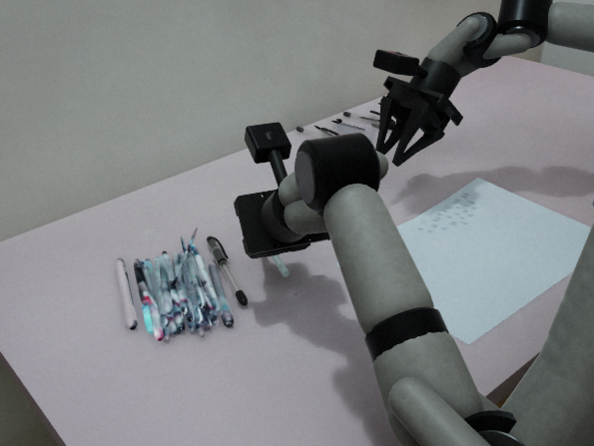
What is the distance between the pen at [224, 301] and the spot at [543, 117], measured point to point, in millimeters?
741 mm
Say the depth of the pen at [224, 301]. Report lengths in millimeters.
796 mm
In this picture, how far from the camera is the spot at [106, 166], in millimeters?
1012 mm
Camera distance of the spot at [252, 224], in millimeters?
748 mm
